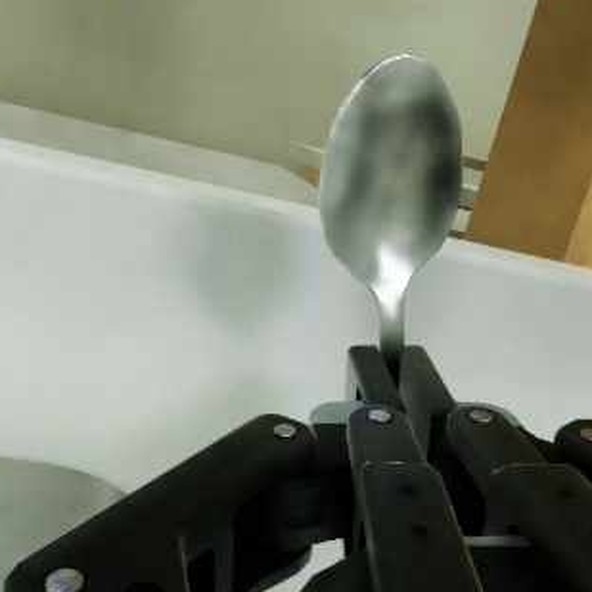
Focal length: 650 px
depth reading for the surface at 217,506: 4 inches
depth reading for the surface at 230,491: 4 inches
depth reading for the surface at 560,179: 13 inches
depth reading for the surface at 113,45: 38 inches
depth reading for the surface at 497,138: 15 inches
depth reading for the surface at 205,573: 4 inches
